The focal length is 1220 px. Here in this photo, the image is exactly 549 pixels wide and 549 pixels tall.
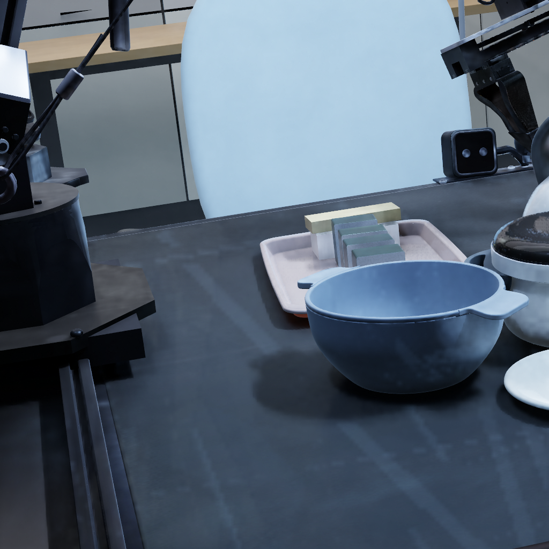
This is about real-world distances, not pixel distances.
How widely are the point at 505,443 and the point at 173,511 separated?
0.579ft

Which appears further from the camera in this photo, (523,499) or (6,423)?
(6,423)

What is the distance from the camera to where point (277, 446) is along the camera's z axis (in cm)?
66.8

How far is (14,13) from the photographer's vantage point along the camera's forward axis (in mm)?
800

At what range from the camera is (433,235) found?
3.304 feet

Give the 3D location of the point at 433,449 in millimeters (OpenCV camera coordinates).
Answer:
(84, 92, 643)

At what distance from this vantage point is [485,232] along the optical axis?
40.85 inches

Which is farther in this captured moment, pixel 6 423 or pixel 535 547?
pixel 6 423

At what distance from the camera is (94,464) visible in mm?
640

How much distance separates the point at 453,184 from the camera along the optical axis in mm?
1223

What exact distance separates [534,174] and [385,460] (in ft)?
2.15

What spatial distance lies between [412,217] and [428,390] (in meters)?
0.42

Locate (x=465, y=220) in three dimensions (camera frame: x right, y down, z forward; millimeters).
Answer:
(170, -48, 1084)

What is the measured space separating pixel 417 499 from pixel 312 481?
0.194 feet

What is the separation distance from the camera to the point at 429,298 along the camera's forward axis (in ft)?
2.60

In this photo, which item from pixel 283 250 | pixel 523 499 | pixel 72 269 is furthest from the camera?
pixel 283 250

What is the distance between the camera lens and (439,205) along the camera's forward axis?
1.15 metres
